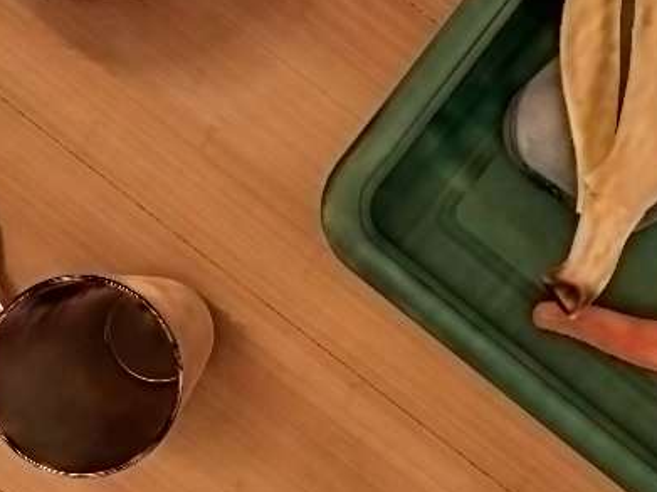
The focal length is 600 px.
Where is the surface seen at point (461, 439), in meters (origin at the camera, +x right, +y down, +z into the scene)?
(0.063, 0.091, 0.282)

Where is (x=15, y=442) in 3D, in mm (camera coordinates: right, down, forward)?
(-107, 68, 214)

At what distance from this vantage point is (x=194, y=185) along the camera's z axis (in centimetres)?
28.3

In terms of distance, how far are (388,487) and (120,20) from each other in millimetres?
252

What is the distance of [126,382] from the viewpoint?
282 mm

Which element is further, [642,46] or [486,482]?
[486,482]

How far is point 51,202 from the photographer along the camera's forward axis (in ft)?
0.95

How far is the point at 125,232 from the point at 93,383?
0.07 meters

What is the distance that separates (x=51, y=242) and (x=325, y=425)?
0.508ft

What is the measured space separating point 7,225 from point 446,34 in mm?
220

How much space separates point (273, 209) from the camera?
28.1 centimetres

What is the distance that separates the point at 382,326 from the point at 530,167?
0.10 metres

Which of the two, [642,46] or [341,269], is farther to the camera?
[341,269]

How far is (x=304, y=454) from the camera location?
28.7 cm

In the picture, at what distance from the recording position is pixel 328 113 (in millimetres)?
277

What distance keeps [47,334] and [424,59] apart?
17.9 centimetres

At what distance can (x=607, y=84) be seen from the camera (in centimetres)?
23.3

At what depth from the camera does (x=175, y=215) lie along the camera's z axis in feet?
0.93

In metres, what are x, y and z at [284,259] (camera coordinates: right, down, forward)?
(-0.020, 0.006, 0.282)

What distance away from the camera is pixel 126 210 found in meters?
0.29
